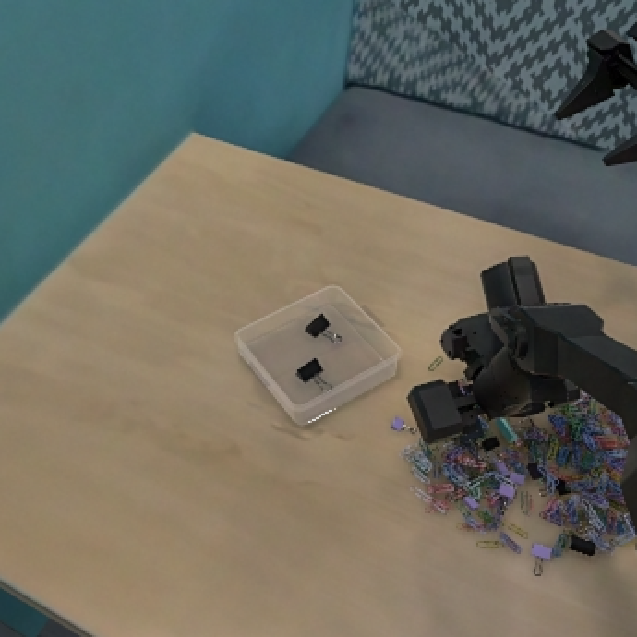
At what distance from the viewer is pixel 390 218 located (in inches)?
50.11

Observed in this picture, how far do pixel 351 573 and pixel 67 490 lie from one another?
33.8 centimetres

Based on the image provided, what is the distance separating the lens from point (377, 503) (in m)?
0.941

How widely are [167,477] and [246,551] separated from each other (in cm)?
13.2

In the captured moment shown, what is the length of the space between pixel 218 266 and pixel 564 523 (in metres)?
0.576

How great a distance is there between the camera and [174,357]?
1.070m

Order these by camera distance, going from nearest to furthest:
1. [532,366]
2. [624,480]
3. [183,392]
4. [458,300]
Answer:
[624,480], [532,366], [183,392], [458,300]

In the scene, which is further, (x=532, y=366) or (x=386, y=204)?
(x=386, y=204)

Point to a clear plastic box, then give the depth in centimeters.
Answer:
(349, 362), 107.4 centimeters

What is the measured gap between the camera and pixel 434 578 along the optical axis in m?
0.885

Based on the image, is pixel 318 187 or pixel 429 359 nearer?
pixel 429 359

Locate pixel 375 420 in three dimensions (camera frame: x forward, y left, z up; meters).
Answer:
(1.017, -0.070, -0.125)

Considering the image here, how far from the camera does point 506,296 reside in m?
0.820

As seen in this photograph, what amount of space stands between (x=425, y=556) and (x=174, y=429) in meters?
0.330

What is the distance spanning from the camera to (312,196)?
4.275ft

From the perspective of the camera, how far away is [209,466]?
37.89 inches

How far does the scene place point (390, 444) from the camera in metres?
0.995

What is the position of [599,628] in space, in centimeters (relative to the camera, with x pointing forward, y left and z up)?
(85.9, -28.3, -31.4)
